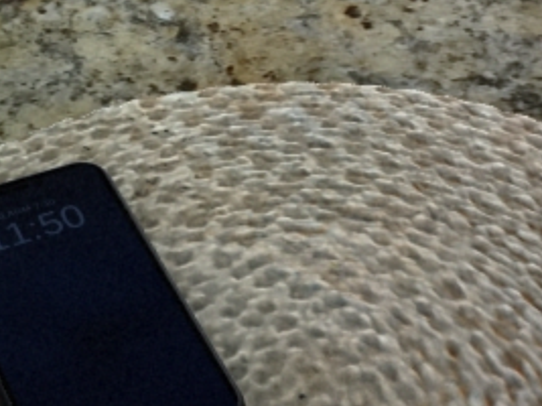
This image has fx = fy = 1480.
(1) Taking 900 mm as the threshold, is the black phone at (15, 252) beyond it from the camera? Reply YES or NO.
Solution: NO.
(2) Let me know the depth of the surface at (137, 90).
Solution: Around 628 mm.
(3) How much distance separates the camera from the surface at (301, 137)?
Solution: Around 600 mm.
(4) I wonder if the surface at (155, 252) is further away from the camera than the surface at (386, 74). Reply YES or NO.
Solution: NO.
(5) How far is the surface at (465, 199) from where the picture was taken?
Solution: Around 573 mm.
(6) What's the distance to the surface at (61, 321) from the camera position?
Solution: Around 504 mm.
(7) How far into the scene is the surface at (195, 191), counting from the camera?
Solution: Around 574 mm.
